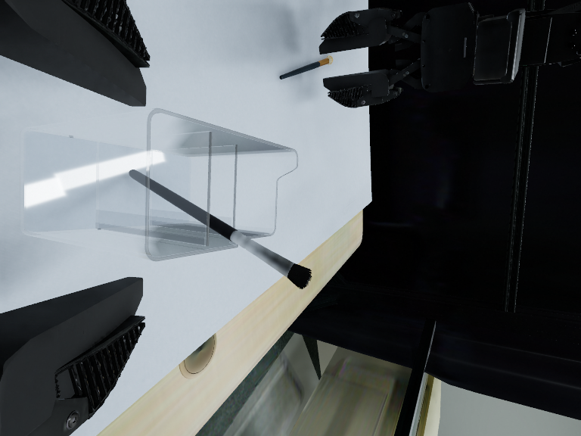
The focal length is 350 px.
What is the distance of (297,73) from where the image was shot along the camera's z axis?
436 millimetres

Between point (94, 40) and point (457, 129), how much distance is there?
1.645 m

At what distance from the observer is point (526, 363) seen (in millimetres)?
1313

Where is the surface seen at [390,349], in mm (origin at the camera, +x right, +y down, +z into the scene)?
(396, 518, 1394)

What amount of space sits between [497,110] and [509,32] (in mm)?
1425

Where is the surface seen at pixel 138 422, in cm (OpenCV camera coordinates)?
(-12.5, 16.8, 28.9)

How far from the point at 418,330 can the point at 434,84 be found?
1.449m

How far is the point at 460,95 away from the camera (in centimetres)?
152.8

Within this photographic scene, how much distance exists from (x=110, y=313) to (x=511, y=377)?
1.442 m

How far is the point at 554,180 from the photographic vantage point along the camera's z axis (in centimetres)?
140.5

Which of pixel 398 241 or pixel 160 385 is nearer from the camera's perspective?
pixel 160 385

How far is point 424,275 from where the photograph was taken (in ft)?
6.188

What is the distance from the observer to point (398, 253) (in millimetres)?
1892

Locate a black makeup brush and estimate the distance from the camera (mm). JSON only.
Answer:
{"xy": [245, 242], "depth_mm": 187}

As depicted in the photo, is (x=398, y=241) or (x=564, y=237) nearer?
(x=564, y=237)

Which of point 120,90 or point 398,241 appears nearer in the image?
point 120,90

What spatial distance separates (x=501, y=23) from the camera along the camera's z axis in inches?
10.00

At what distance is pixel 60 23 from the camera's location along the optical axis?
0.337 feet
